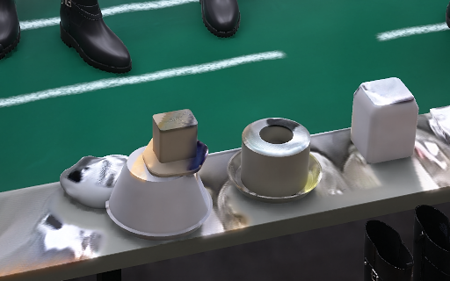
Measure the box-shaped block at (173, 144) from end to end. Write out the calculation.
Real span ≈ 12.5 cm
Opposite edges: (168, 112), (179, 176)
Span in the image = √((179 - 168)² + (176 - 112)²) = 65 px
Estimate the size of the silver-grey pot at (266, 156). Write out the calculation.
Real span ≈ 17.8 cm
Opposite edges: (259, 200), (297, 123)
Span in the image = √((297 - 259)² + (200 - 123)²) = 86 px
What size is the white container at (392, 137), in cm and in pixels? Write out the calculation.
Real span ≈ 16.9 cm
Opposite edges: (384, 79), (384, 161)
Span in the image = 161 - 79 = 82 px
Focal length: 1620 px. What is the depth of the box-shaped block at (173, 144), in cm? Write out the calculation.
Distance from the camera = focal length · real span / span in the image = 1620 · 12.5 / 65 = 311.5 cm
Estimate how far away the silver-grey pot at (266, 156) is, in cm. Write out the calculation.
Distance from the camera = focal length · real span / span in the image = 1620 · 17.8 / 86 = 335.3 cm
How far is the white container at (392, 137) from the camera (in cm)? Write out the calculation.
Distance from the camera = focal length · real span / span in the image = 1620 · 16.9 / 82 = 333.9 cm
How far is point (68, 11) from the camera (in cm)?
365.4
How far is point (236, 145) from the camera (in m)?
3.398
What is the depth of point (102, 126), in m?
3.441
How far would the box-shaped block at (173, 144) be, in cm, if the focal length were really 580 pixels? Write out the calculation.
Distance from the camera = focal length · real span / span in the image = 580 · 12.5 / 65 = 111.5 cm
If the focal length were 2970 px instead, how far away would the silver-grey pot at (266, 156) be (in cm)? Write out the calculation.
Distance from the camera = focal length · real span / span in the image = 2970 · 17.8 / 86 = 614.7 cm
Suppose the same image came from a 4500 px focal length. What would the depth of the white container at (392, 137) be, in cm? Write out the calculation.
Distance from the camera = focal length · real span / span in the image = 4500 · 16.9 / 82 = 927.4 cm
